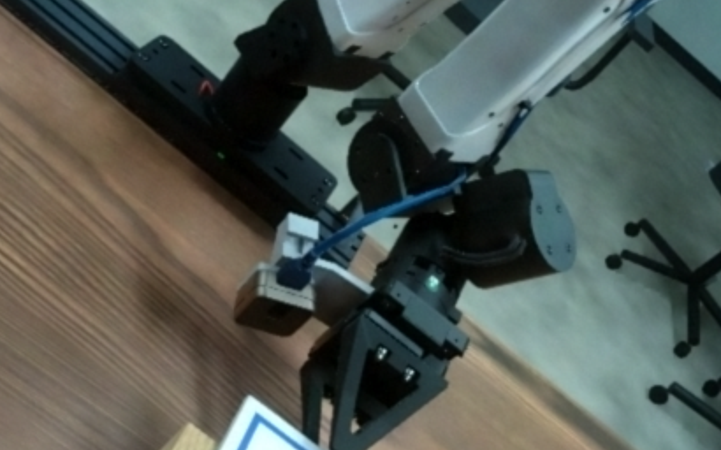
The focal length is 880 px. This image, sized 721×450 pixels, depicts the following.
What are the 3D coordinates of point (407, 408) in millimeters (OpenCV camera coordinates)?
(27, 107, 506)

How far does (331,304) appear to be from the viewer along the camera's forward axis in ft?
1.845

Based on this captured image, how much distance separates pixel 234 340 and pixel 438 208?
0.174m

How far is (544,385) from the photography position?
84.6cm

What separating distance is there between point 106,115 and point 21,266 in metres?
0.192

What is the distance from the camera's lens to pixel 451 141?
1.872ft

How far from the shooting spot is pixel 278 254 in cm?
53.4

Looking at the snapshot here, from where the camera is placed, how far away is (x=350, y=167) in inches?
24.35

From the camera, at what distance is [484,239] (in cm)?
55.8

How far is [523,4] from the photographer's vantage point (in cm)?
54.2

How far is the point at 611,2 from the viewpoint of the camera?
513 millimetres

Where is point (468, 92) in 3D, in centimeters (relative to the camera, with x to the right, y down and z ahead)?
(6.8, -8.4, 56.5)

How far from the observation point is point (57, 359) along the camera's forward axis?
20.47 inches

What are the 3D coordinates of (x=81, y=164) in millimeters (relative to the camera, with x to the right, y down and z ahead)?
(-208, -45, 647)

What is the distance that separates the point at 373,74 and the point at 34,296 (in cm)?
30.4

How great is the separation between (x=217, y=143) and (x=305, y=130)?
5.612ft

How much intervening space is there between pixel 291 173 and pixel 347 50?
0.142 meters
